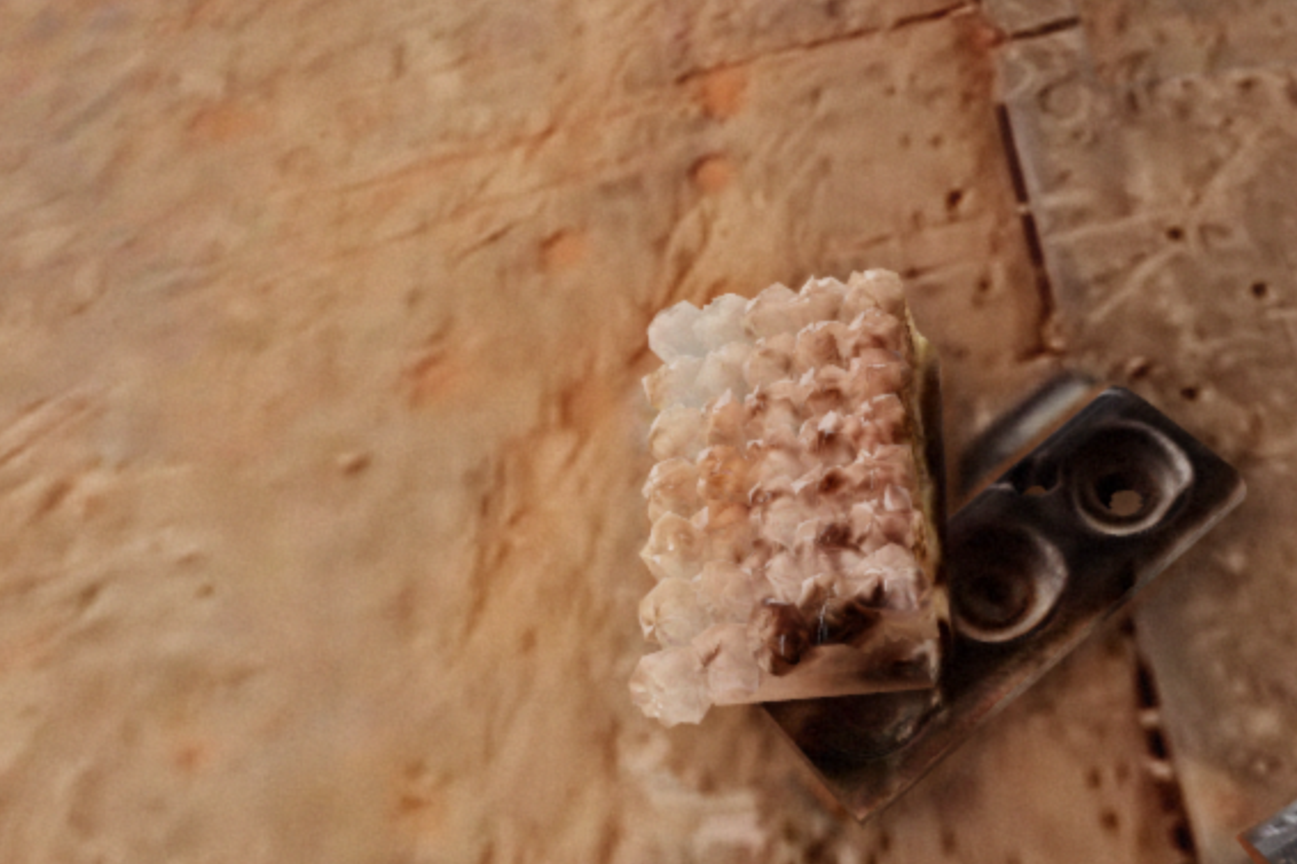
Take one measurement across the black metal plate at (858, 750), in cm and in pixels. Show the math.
Actual size ≈ 8.8 cm
Opposite edges: (804, 764), (1185, 431)
Apparent size = √((1185 - 804)² + (764 - 431)²) = 506 px
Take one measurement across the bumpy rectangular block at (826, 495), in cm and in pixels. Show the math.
Actual size ≈ 5.2 cm
Opposite edges: (646, 503), (946, 491)
Apparent size = √((946 - 646)² + (503 - 491)²) = 300 px
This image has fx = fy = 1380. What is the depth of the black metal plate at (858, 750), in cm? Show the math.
Distance = focal length · actual size / apparent size = 1380 · 8.8 / 506 = 24.0 cm
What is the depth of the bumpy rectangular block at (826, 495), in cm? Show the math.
Distance = focal length · actual size / apparent size = 1380 · 5.2 / 300 = 23.9 cm
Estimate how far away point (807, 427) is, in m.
0.234
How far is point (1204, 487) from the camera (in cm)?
23.4
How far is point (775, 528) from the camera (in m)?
0.225
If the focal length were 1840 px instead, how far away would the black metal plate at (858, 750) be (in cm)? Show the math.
Distance = focal length · actual size / apparent size = 1840 · 8.8 / 506 = 32.0 cm
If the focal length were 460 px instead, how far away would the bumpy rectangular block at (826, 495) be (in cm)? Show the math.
Distance = focal length · actual size / apparent size = 460 · 5.2 / 300 = 8.0 cm
